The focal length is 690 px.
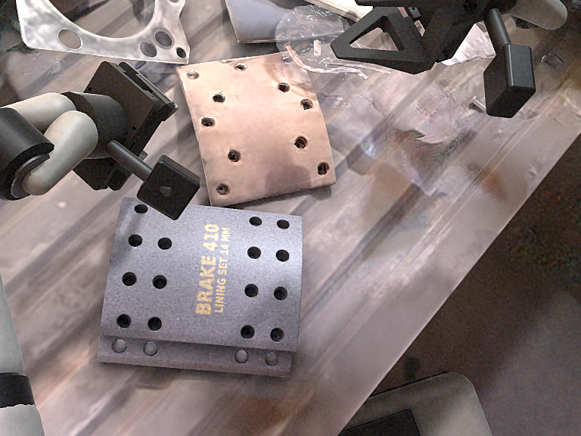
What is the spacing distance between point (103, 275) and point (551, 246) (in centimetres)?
112.6

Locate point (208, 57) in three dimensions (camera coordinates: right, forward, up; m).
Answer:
(-0.101, 0.857, 0.198)

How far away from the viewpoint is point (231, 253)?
72.6 centimetres

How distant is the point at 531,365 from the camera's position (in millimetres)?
1446

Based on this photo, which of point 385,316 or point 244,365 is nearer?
point 244,365

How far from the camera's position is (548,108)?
907mm

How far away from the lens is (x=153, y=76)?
33.06 inches

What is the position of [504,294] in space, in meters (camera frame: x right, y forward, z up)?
(0.460, 1.492, -0.164)

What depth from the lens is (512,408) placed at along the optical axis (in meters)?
1.408

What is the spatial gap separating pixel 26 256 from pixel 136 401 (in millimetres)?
193

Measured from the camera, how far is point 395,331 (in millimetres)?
770

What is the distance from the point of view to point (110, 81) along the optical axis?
618 mm

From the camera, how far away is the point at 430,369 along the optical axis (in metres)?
1.410

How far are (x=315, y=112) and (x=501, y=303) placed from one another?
85.2 cm

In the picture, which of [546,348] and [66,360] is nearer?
[66,360]

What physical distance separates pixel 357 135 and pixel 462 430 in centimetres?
61.3

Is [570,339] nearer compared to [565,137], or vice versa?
[565,137]
